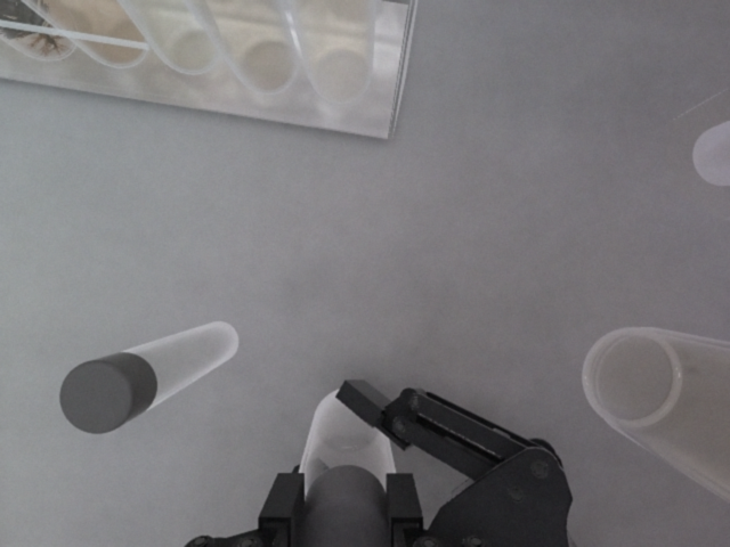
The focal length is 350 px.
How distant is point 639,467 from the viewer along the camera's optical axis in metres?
0.180

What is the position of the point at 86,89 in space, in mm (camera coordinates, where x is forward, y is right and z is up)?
(177, -140, 92)

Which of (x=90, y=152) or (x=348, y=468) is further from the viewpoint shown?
(x=90, y=152)

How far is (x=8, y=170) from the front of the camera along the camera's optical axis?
179 millimetres

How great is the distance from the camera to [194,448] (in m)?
0.179

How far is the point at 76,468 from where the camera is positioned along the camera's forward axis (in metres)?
0.178

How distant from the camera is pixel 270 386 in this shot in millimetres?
179

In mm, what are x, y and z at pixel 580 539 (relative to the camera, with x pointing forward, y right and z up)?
(179, 109, -135)

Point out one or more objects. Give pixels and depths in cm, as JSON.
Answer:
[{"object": "clear vial", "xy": [213, 339], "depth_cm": 15.2}]

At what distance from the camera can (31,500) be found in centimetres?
17.8

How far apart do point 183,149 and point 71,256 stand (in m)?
0.078

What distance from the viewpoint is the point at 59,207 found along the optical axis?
0.179 meters

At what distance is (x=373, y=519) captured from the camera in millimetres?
92

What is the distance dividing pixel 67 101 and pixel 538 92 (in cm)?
24.0

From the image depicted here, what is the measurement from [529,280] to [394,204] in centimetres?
8.0

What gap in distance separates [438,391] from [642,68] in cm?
19.6

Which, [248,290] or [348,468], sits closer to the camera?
[348,468]
